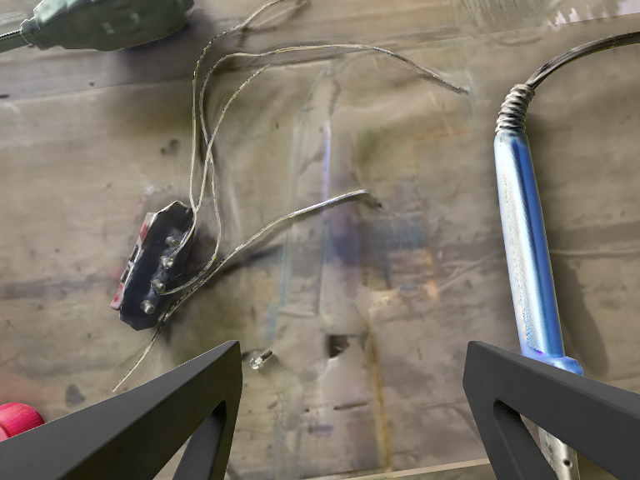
(1) Along the approach direction, how far is the power cord at 628,37 past the fingertips (centimetres)?
Solution: 9.1cm
(2) Do you need to move left to be aligned with the power cord at 628,37? (yes/no)
Solution: no
(3) Gripper needs to go left or right to reach the blue soldering iron at 540,318?
Solution: right
(4) How should I move, left or right, to get my gripper in line with the surface at 527,157?
Solution: right
(5) Left or right of the claw is the surface at 138,242?
Solution: left
(6) In the wrist camera, up or down from the end effector centerline, how far is the power cord at 628,37 (centimetres)?
Solution: up by 10.1cm
(7) What's the lateral misalignment of the surface at 141,10 relative to the jaws (centimetres)?
Solution: left by 8.9cm
